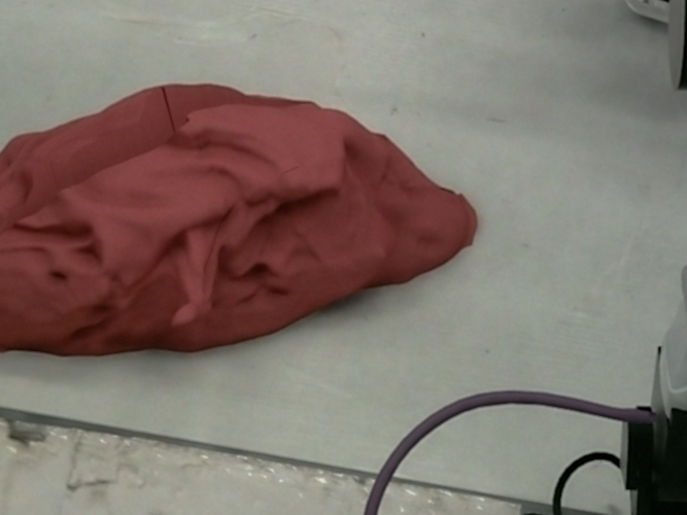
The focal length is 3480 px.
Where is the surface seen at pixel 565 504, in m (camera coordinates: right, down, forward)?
(0.121, 0.135, 1.908)

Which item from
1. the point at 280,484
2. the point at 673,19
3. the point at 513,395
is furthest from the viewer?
the point at 280,484

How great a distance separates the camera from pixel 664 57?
2130mm

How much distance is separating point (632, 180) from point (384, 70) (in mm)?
169

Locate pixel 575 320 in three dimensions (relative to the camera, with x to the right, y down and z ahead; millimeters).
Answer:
(132, 36, 1992)

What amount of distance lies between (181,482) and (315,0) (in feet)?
1.26

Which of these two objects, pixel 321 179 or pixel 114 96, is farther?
pixel 114 96

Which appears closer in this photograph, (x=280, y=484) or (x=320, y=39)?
(x=280, y=484)

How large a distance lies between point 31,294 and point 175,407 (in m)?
0.10

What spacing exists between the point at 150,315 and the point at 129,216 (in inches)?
2.46

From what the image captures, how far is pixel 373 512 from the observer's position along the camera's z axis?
176.3cm

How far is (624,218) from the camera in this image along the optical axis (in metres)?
2.04

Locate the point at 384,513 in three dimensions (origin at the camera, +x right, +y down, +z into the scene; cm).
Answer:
(2.2, 13.9, 189.0)

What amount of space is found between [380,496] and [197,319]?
0.601ft

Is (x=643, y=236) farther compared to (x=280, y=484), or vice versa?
(x=643, y=236)

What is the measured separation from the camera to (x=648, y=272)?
6.620 ft

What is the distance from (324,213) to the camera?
1.94 m

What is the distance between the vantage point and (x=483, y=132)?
6.838 ft

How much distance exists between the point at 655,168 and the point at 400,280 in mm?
179

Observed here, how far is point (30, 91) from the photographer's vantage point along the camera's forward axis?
2.09 meters

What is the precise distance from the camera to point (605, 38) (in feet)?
7.02

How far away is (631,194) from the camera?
6.747 ft

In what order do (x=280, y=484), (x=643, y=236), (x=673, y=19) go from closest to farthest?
(x=673, y=19) < (x=280, y=484) < (x=643, y=236)
